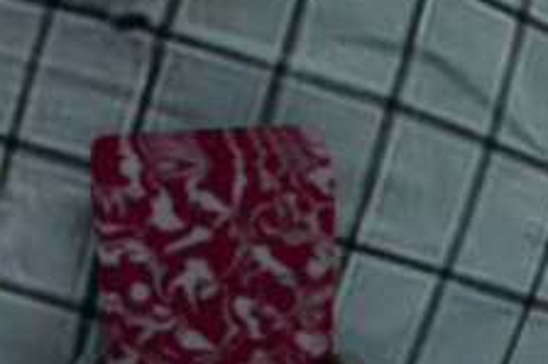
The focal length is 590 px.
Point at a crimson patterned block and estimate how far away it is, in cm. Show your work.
Location: (243, 340)
Opposite edges: (103, 307), (332, 296)
Apparent span = √((332 - 103)² + (307 - 296)²) = 229 px
True span ≈ 5.8 cm
Distance from the camera = focal length · true span / apparent span = 590 · 5.8 / 229 = 14.9 cm
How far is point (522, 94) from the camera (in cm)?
18.4
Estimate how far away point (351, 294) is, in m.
0.195
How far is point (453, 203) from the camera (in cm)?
19.0
